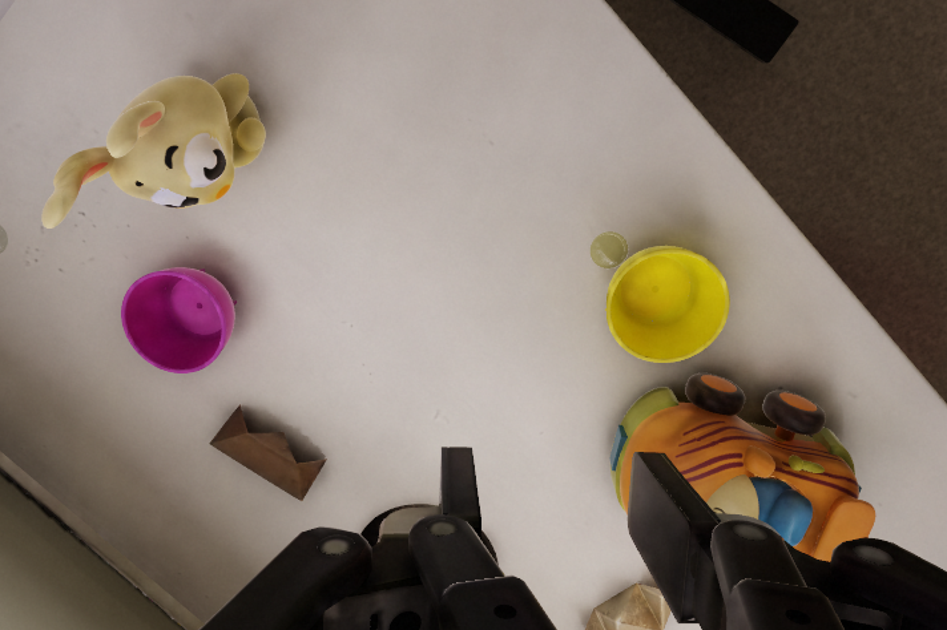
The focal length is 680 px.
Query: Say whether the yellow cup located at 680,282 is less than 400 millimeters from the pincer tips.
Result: Yes
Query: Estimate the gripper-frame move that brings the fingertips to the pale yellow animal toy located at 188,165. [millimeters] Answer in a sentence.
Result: Head 128 millimeters left, 79 millimeters up and 134 millimeters forward.
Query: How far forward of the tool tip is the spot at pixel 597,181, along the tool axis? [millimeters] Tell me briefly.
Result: About 203 millimeters along the axis.
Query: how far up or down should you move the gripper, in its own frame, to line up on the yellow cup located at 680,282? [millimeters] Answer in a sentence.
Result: The up/down offset of the yellow cup located at 680,282 from the tool axis, in the gripper's frame, is 19 millimeters up.
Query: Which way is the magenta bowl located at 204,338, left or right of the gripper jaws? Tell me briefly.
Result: Left, as far as I can tell.
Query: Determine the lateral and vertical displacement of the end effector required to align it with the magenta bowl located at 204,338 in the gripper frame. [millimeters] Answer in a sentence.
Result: To line the gripper up with the magenta bowl located at 204,338 in its own frame, it should move 162 millimeters left and 20 millimeters down.
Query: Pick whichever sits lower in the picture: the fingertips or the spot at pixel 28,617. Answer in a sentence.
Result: The spot at pixel 28,617 is lower in the picture.
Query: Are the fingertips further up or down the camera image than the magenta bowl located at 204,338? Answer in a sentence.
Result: In the camera image, the fingertips appear further down.
